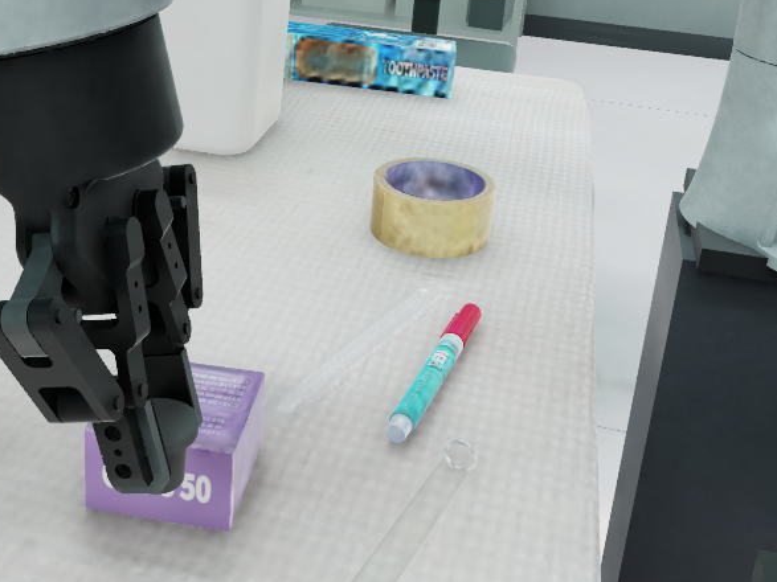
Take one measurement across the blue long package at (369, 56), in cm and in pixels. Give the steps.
Actual span ≈ 6.5 cm
Edge pixels: (366, 88), (373, 31)
Apparent span = sqrt((373 - 366)^2 + (88 - 31)^2) = 57 px
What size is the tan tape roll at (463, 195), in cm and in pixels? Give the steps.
Actual span ≈ 8.9 cm
Edge pixels: (372, 202), (492, 213)
Apparent span = sqrt((492 - 372)^2 + (213 - 202)^2) = 121 px
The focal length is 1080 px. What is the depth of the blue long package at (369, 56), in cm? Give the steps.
Depth = focal length * actual span / apparent span = 1080 * 6.5 / 57 = 123.2 cm
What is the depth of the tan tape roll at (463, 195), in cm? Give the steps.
Depth = focal length * actual span / apparent span = 1080 * 8.9 / 121 = 79.4 cm
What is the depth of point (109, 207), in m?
0.377
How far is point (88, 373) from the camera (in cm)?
35.0
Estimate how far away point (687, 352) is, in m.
0.843
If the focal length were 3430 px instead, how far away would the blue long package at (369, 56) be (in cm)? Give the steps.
Depth = focal length * actual span / apparent span = 3430 * 6.5 / 57 = 391.1 cm
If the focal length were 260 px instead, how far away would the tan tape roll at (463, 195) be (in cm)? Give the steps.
Depth = focal length * actual span / apparent span = 260 * 8.9 / 121 = 19.1 cm
